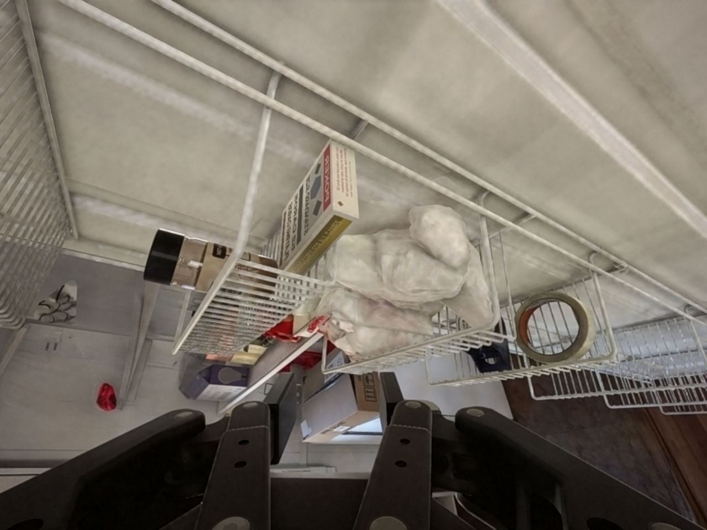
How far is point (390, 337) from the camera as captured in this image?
1.215 ft

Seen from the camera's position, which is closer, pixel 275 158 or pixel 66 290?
pixel 275 158

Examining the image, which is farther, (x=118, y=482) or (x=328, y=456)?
(x=328, y=456)

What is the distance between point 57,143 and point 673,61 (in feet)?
1.389

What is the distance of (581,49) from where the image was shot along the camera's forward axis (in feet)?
0.638

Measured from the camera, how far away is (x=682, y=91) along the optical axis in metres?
0.211

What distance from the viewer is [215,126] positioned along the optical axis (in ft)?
0.791

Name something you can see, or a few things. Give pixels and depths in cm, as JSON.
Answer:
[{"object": "purple box", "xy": [206, 383], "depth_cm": 112.5}, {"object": "long carton", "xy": [300, 250], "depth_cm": 21.6}]

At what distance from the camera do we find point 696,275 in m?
0.433

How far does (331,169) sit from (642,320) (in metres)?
0.706

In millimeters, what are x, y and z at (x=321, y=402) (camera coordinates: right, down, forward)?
(-125, 539, 1279)

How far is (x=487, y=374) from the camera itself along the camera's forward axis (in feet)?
1.485

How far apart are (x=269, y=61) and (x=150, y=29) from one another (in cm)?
6.6

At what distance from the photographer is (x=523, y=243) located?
0.387m

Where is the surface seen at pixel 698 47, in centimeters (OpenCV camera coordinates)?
(19.8, -12.5, 18.7)

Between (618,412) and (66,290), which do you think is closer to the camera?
(66,290)

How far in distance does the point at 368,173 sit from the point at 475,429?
0.772 feet

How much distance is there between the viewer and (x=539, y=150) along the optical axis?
9.91 inches
